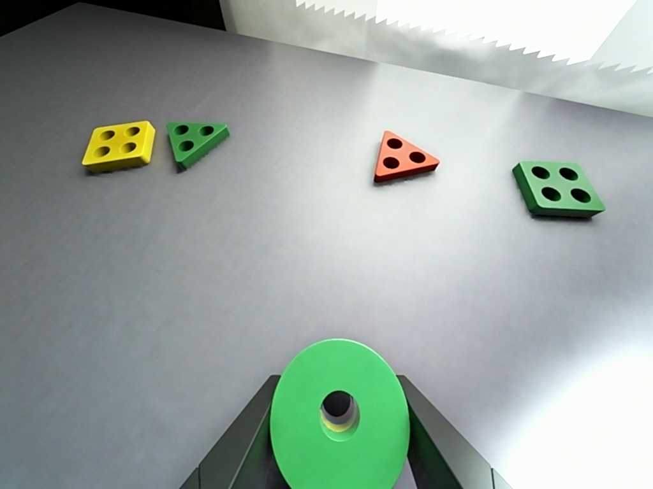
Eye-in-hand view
How far off is the green square at (551, 178) from the yellow square at (118, 145)? [cm] Number only.
33.5
How far does the camera sit from the green triangle at (196, 134)? [cm] Number only.
17.7
camera to the green square at (551, 178) longer than camera to the green ring at (361, 373)? Answer yes or no.
Yes.
Length of the straight line joining the red triangle at (389, 155) and the green triangle at (196, 134)? [cm] Number only.
16.1
Is the red triangle at (389, 155) or the point at (447, 343) the nearer one?
point at (447, 343)
